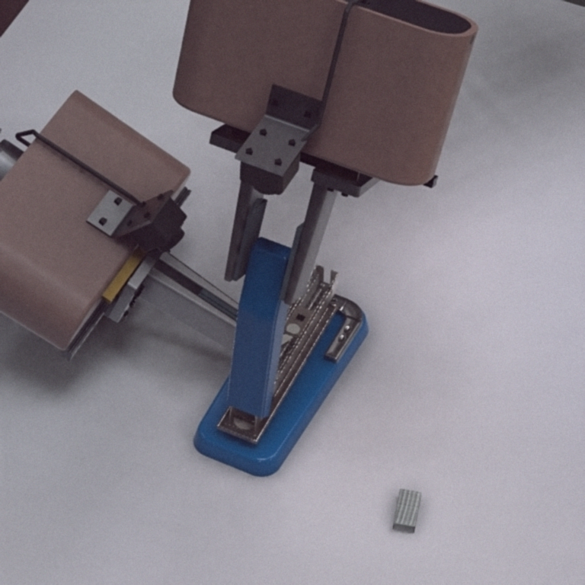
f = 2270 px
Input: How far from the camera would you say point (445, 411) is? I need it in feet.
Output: 4.3 ft.
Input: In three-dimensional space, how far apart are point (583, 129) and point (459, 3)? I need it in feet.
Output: 0.5 ft.
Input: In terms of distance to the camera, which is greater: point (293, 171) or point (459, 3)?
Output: Point (459, 3).
